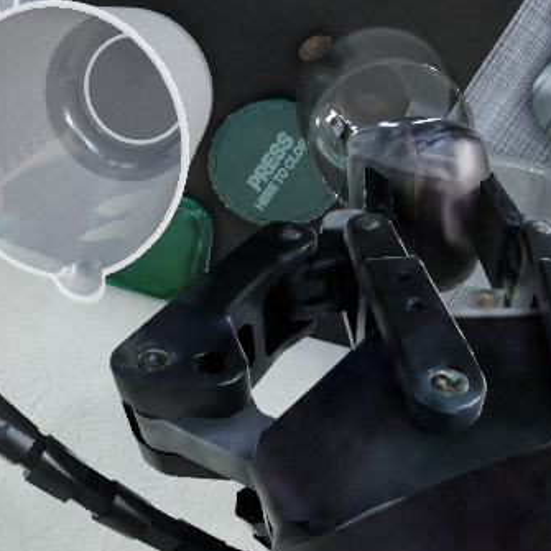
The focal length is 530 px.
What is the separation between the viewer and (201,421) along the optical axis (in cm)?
8.7

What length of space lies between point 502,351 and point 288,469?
0.142 feet

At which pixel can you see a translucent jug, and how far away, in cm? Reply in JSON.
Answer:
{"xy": [73, 143], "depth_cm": 32.2}

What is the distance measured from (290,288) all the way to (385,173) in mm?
52

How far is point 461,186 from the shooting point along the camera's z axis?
0.14 meters

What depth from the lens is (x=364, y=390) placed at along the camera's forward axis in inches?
3.22

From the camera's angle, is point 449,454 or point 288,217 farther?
point 288,217

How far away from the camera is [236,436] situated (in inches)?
3.30

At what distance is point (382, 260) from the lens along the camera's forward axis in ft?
0.33

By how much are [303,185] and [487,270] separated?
0.665ft

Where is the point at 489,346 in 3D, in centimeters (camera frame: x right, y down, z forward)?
(3.7, 1.3, 8.8)

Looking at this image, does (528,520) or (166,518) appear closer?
(528,520)

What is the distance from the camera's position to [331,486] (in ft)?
0.22

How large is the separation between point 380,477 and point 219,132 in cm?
28.2

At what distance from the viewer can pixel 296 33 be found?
0.29 meters

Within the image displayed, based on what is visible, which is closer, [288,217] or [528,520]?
[528,520]

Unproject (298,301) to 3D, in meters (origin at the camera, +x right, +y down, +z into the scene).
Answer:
(0.005, 0.006, 0.126)

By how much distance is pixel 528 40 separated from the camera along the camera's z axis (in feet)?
0.89
